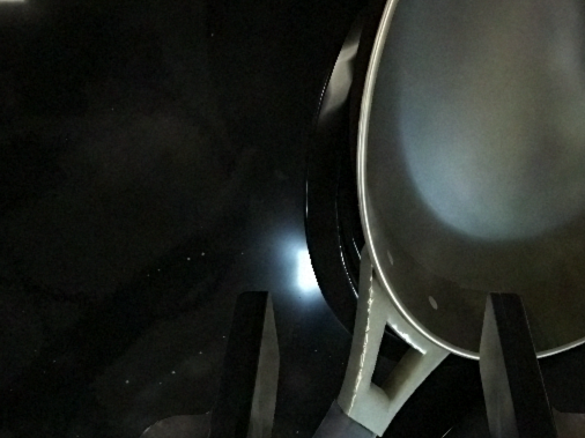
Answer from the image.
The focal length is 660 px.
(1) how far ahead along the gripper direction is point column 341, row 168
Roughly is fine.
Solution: I'd say 0.10 metres.
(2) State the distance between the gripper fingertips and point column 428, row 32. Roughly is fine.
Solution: Approximately 0.11 metres.
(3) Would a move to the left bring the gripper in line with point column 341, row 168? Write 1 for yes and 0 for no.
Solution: 1
